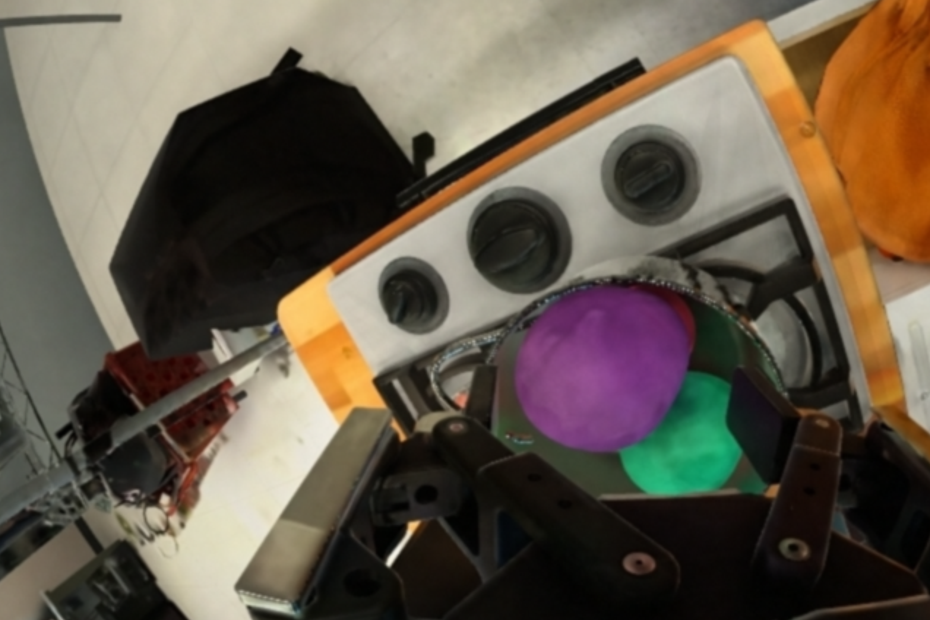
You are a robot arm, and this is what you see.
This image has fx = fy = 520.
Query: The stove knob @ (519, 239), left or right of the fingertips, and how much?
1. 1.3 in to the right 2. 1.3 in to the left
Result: 2. 1.3 in to the left
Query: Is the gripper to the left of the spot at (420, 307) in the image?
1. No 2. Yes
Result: 1. No
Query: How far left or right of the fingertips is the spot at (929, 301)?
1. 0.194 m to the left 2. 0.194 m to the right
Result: 2. 0.194 m to the right
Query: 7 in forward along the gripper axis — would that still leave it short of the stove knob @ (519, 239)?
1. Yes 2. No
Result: 2. No
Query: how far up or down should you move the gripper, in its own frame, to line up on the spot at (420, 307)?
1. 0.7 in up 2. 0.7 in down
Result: 2. 0.7 in down
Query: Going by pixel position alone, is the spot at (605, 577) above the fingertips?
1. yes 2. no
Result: 2. no
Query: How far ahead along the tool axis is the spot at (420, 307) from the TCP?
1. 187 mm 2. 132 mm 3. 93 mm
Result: 2. 132 mm
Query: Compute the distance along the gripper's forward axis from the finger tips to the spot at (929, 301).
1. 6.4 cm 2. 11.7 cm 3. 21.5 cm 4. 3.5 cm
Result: 1. 6.4 cm
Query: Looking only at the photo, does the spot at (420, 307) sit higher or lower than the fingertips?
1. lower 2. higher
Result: 2. higher
